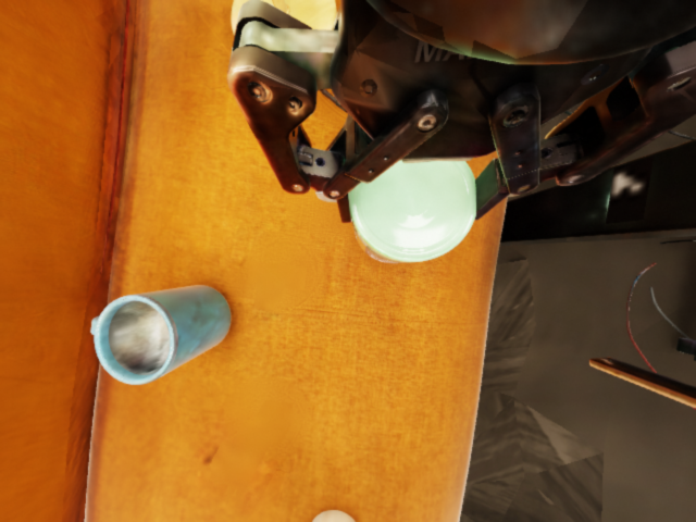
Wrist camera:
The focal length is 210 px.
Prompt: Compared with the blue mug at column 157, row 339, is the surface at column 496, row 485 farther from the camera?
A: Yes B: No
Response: A

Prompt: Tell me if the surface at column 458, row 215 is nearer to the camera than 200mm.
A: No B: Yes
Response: B

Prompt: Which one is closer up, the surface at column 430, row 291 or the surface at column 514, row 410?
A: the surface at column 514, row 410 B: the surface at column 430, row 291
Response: B

